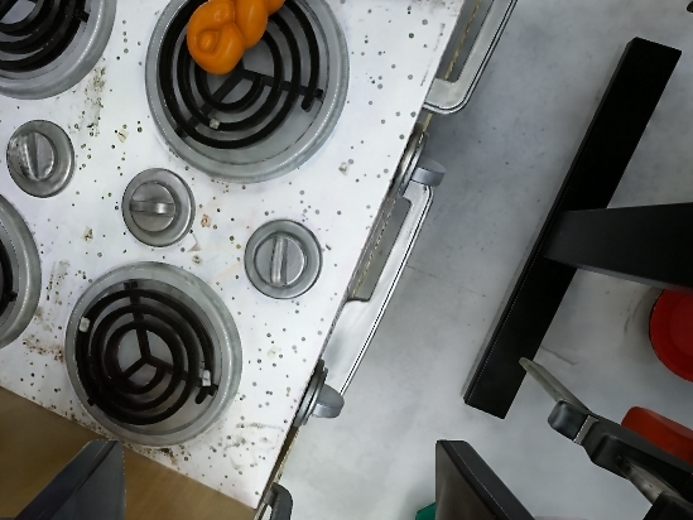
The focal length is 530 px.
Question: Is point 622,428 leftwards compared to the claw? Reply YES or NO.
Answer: NO

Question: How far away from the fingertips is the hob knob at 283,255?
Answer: ~232 mm

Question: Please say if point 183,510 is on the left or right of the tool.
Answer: left

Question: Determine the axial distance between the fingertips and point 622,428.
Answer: ~148 mm

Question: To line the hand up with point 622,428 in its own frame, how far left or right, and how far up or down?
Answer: 171 mm right and 44 mm down

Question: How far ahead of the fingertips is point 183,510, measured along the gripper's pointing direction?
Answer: ~229 mm

